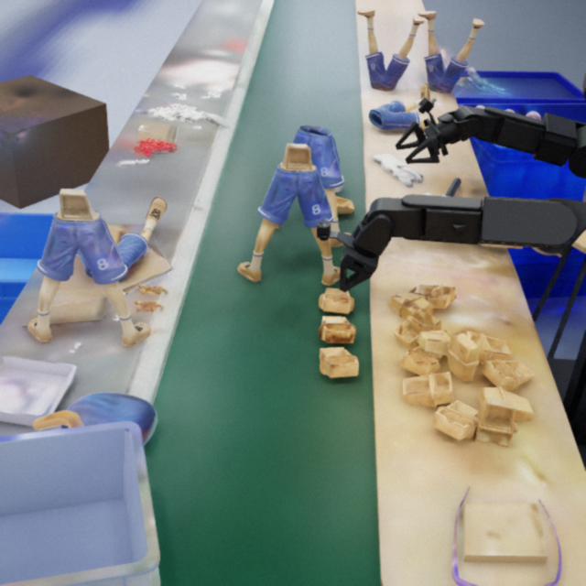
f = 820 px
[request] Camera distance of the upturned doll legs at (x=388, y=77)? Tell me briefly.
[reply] Around 2.87 m.
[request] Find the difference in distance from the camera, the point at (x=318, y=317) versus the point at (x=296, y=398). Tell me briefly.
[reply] 0.22 m behind.
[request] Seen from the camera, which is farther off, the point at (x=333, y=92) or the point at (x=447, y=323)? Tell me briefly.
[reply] The point at (x=333, y=92).
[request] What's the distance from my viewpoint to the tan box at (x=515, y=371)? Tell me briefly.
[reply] It's about 1.55 m away.
